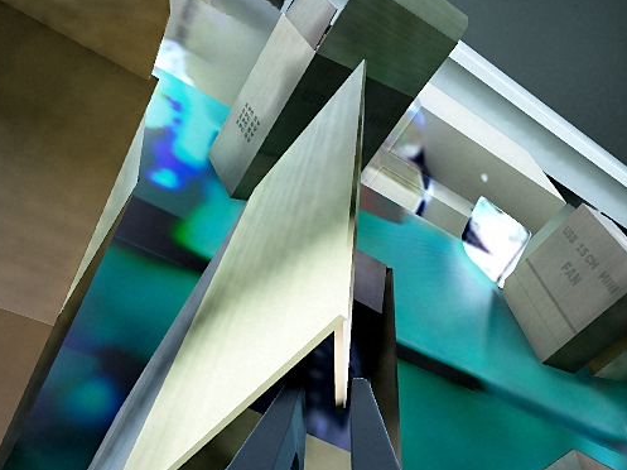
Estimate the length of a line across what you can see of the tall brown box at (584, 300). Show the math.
True size ≈ 21.4 cm
Edge pixels: (536, 248), (620, 338)
Apparent size = √((620 − 536)² + (338 − 248)²) = 123 px
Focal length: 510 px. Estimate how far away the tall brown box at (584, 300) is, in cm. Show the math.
Depth = focal length × true size ÷ apparent size = 510 × 21.4 ÷ 123 = 88.7 cm
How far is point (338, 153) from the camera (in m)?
0.162
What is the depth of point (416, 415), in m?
0.593
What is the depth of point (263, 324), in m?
0.116
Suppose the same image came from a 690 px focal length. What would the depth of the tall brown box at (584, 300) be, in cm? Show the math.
Depth = focal length × true size ÷ apparent size = 690 × 21.4 ÷ 123 = 120.0 cm
